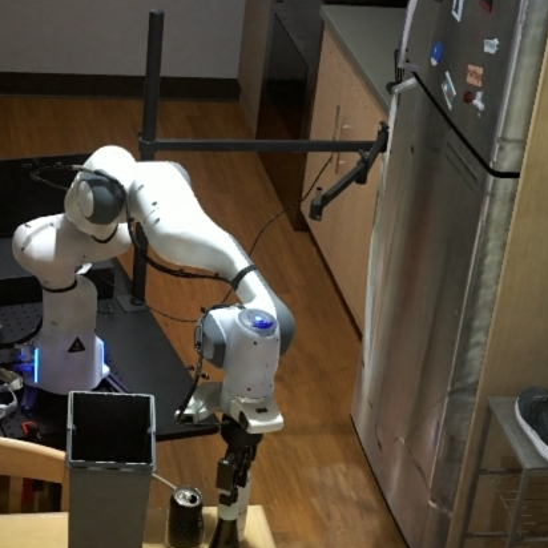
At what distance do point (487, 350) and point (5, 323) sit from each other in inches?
45.38

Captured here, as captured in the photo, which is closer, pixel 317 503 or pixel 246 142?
pixel 246 142

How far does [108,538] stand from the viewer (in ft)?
9.006

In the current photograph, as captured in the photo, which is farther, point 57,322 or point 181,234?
point 57,322

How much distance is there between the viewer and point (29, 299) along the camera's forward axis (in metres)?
3.804

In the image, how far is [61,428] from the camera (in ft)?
11.040

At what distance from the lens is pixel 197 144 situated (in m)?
3.707

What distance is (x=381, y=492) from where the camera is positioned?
459.0 centimetres

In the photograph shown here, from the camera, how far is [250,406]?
2735 mm

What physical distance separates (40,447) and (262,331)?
25.46 inches

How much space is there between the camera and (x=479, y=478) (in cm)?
411.9

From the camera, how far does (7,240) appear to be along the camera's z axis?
391.7 cm

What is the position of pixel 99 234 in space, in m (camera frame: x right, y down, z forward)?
(-0.346, -0.078, 3.224)

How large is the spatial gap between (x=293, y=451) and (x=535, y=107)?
1535 mm

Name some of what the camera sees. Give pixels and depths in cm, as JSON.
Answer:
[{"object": "shoe rack", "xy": [502, 410], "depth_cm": 389.3}, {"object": "gray bin", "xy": [112, 503], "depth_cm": 270.8}]

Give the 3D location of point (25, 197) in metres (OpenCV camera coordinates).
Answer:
(-0.588, -0.181, 3.865)

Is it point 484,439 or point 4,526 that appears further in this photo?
point 484,439

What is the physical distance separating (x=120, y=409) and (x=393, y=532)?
178.5cm
